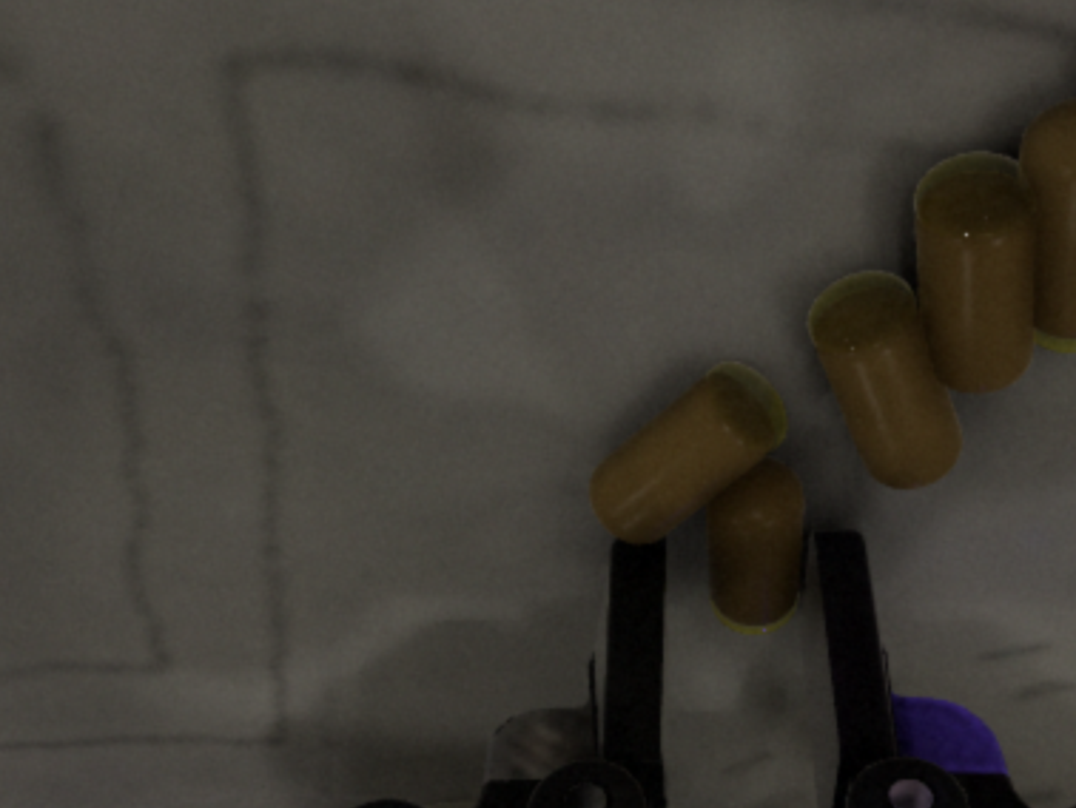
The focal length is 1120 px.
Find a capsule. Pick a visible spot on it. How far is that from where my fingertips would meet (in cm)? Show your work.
Where the fingertips would meet: at (739, 581), depth: about 15.2 cm
Capsule: at (744, 578), depth: about 14.0 cm
Forward = object depth - fingertip depth = 14.0 - 15.2 = -1.2 cm
Right of the fingertips: about 0.0 cm
Down from the fingertips: about -0.2 cm
Total distance = sqrt(forward^2 + right^2 + down^2) = sqrt((-1.2)^2 + 0.0^2 + (-0.2)^2) = 1.2 cm
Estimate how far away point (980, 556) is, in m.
0.15
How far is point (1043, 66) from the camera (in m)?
0.11
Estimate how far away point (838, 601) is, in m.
0.13
